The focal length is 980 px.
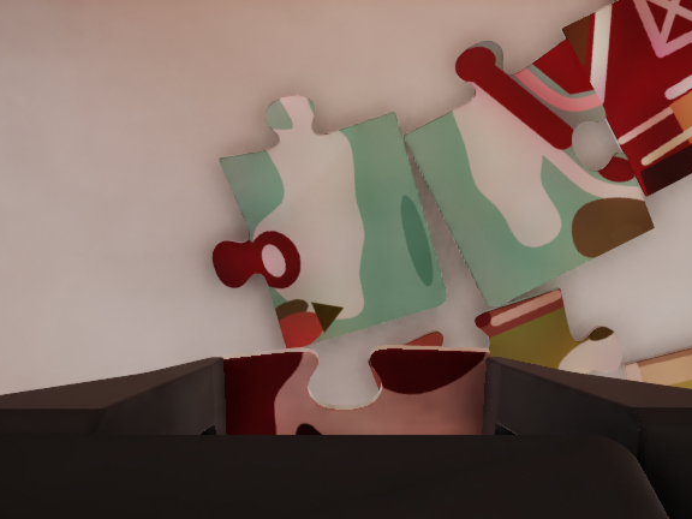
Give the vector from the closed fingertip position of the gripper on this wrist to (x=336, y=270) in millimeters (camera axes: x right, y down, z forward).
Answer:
(-4, -20, 75)

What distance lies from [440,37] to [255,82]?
0.153 ft

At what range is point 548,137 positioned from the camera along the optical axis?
0.798 feet

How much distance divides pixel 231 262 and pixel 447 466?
0.163 m

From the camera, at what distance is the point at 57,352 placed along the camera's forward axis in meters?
0.250

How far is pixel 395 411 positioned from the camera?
17.0cm

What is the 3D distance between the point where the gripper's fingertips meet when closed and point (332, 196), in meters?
0.082

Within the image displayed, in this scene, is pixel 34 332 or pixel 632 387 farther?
pixel 34 332

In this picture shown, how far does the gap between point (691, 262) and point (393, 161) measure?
0.082 metres

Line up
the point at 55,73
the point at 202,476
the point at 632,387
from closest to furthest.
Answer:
the point at 202,476 < the point at 632,387 < the point at 55,73

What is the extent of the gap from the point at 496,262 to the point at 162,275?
0.277 feet

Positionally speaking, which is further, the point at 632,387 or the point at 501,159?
the point at 501,159

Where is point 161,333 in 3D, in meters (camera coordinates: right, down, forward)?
(-0.047, 0.019, 0.251)

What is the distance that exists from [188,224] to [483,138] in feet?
0.251

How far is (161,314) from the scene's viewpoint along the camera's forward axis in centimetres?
25.0

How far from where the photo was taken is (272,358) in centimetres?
16.7

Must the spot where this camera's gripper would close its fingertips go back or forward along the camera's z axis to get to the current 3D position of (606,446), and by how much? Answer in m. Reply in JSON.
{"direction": "back", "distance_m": 0.083}

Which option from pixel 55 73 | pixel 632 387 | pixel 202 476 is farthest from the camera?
pixel 55 73

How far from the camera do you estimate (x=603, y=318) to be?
0.255 meters

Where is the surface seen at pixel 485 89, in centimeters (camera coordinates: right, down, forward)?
(3.4, -4.2, 24.1)

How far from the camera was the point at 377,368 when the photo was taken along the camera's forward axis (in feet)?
0.550

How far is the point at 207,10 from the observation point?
0.777 ft

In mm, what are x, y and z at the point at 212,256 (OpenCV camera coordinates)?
(-34, -1, 248)

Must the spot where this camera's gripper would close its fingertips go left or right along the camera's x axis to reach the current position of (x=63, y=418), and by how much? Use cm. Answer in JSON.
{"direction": "left", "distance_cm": 2.8}

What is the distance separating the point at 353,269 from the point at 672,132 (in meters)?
0.086

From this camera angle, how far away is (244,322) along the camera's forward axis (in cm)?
25.1
